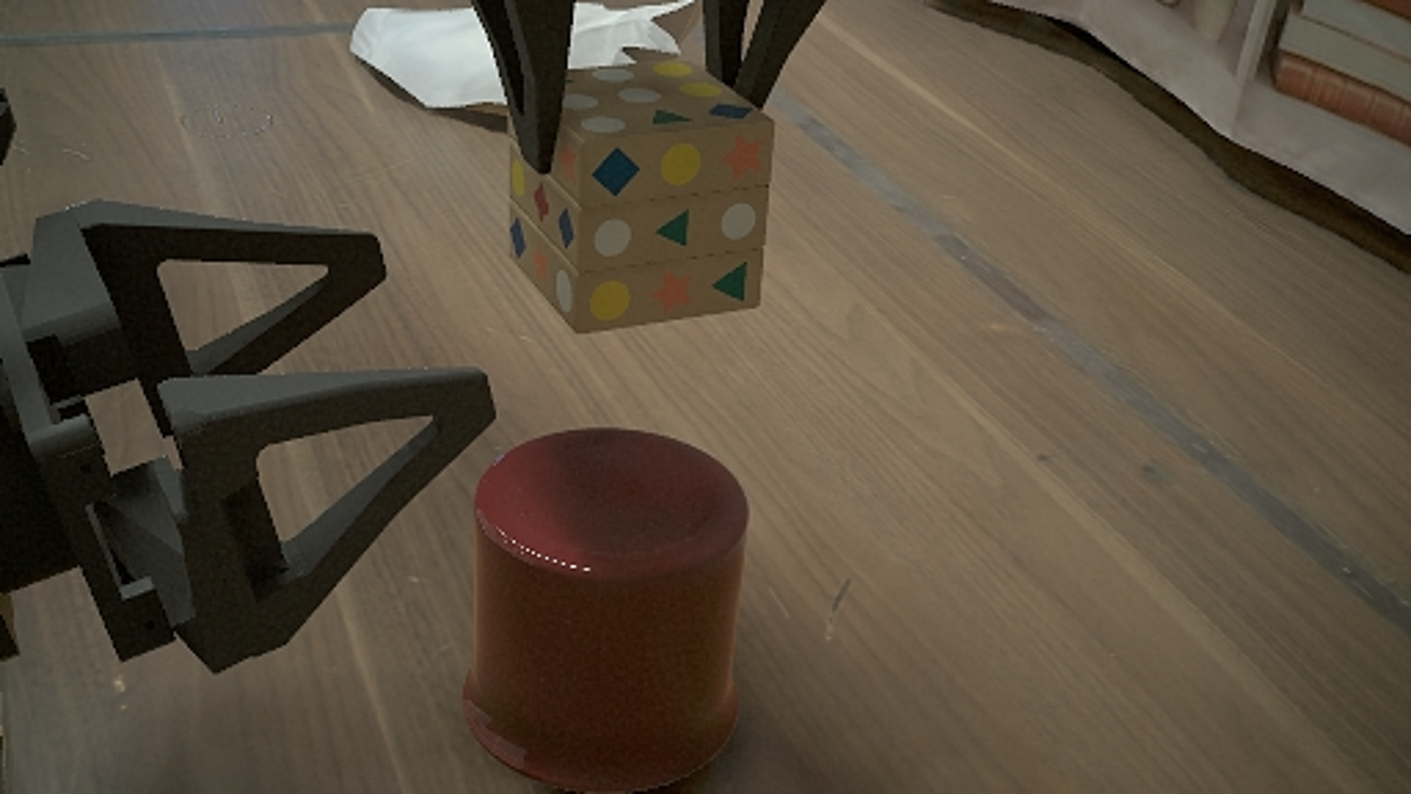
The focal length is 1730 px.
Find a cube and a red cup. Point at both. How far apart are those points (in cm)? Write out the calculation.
Cube: at (593, 243), depth ≈ 46.0 cm
Red cup: at (626, 605), depth ≈ 48.7 cm
Offset in the image plane ≈ 9.9 cm
Depth offset = 48.7 - 46.0 = 2.7 cm
Straight-line distance = √(offset in the image plane² + depth offset²) = √(9.9² + 2.7²) = 10.3 cm
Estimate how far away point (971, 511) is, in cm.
67.2
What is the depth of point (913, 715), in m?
0.562
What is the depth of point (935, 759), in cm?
54.4
